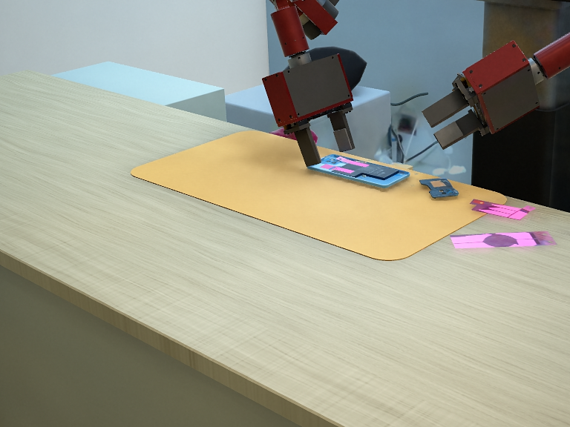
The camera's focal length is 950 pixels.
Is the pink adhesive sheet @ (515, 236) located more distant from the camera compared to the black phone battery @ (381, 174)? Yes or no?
No.
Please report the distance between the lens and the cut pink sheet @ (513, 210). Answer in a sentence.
The camera is 4.5 feet from the cut pink sheet @ (513, 210).
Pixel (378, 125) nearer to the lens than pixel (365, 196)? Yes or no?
No.
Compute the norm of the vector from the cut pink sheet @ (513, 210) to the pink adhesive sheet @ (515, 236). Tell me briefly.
roughly 0.3 feet
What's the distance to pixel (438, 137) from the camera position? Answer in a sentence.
It's about 4.7 feet away.
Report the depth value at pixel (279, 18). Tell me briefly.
5.0 feet or so.
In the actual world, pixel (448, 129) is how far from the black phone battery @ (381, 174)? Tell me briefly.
Roughly 0.4 feet in a straight line.
